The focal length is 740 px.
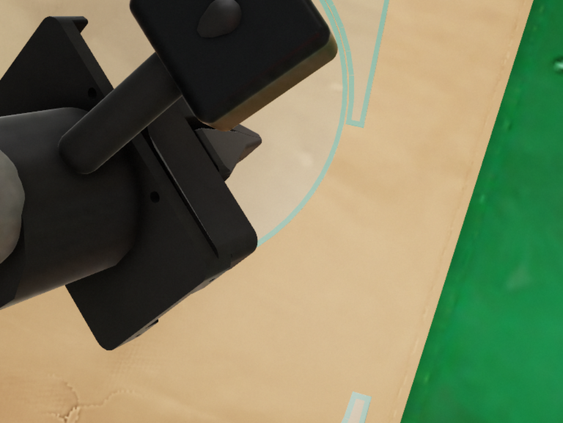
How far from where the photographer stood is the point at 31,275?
0.211 metres

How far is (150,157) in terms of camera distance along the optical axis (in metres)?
0.237

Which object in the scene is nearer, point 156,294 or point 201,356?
point 156,294

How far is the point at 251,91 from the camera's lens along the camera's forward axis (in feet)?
0.630

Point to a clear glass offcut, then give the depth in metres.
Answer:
(357, 405), 0.327 metres

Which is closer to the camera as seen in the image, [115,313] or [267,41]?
[267,41]

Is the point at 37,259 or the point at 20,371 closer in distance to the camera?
the point at 37,259

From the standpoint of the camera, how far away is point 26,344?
334mm

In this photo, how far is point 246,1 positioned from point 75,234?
0.277 feet

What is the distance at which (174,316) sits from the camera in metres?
0.336

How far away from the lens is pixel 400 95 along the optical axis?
1.152 ft

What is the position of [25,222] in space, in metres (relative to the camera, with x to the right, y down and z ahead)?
(-0.070, 0.003, 0.202)

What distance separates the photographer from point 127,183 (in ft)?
0.767

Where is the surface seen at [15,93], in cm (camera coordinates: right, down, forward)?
(-9.4, -4.2, 26.1)

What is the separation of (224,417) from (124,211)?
0.134 meters

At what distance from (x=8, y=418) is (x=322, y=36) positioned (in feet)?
0.774

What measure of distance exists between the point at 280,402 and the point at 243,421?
0.018 meters

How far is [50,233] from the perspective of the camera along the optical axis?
210mm
